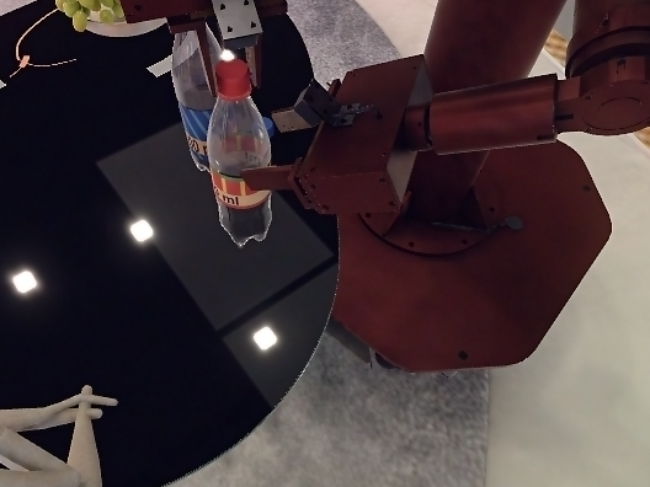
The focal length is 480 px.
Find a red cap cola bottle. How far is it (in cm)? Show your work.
Position in the image: (233, 146)
Edge pixels: (210, 170), (270, 160)
Span in the image = sqrt((270 - 210)^2 + (170 - 160)^2) = 61 px
Real span: about 6.1 cm
Distance = focal length * real span / span in the image = 480 * 6.1 / 61 = 48.0 cm
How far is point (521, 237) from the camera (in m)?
0.79
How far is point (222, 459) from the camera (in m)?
0.83
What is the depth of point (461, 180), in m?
0.70
